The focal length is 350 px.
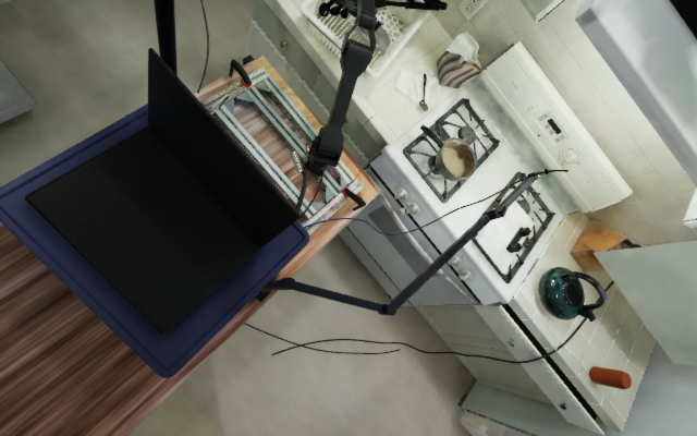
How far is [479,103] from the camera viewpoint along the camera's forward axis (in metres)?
1.511

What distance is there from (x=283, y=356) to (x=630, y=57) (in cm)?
181.4

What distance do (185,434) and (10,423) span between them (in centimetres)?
100.6

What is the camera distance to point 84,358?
32.67 inches

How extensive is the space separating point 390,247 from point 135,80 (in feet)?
5.307

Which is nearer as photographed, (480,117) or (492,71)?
(492,71)

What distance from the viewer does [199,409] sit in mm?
1641

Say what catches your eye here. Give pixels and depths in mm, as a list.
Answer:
- white dish rack (378,71): 1177 mm
- white cloth (413,80): 1372 mm
- burner grate (407,150): 1273 mm
- laptop (129,208): 733 mm
- dark green kettle (555,301): 1307 mm
- measuring spoons (335,9): 1255 mm

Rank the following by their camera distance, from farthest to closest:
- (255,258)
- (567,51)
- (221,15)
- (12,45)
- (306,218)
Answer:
(221,15) > (12,45) > (567,51) > (306,218) > (255,258)

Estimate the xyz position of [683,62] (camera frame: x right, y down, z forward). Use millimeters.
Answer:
(775, -359, 798)

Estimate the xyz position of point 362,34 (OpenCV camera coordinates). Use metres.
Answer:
(0.049, -0.656, 1.233)

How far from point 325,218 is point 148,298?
1.795 ft

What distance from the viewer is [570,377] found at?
4.602 ft

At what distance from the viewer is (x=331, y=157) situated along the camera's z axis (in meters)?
1.072

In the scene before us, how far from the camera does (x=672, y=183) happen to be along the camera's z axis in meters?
1.290

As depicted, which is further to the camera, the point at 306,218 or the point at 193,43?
the point at 193,43

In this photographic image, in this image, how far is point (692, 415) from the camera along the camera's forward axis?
1.301 metres

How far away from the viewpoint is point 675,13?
0.789 metres
